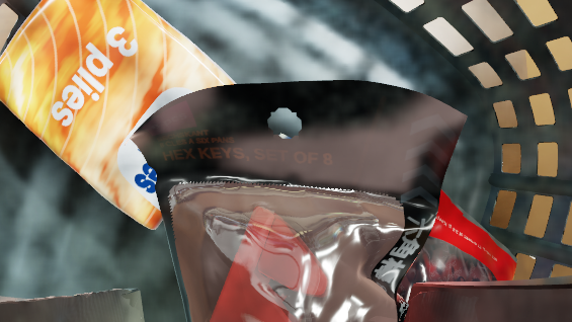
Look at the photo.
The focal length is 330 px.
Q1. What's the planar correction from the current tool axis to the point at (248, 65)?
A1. 0.9cm left, 7.4cm up

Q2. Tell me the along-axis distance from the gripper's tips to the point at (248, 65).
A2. 4.8cm

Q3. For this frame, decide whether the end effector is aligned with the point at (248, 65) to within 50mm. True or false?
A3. false

